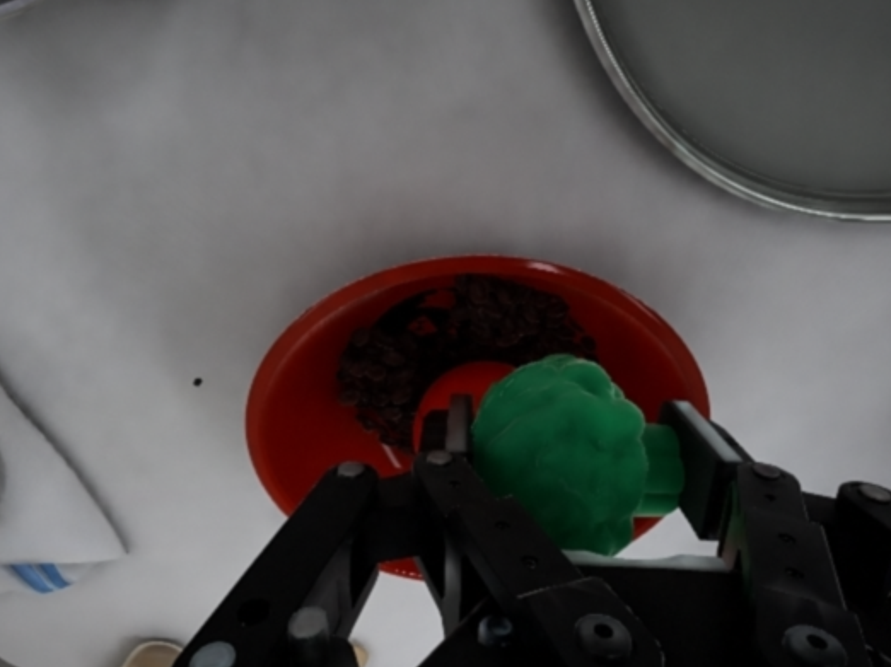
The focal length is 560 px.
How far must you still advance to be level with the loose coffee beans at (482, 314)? Only counting the approach direction, the loose coffee beans at (482, 314) is forward of the fingertip plane by 2.2in.
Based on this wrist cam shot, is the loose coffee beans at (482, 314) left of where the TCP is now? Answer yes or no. Yes
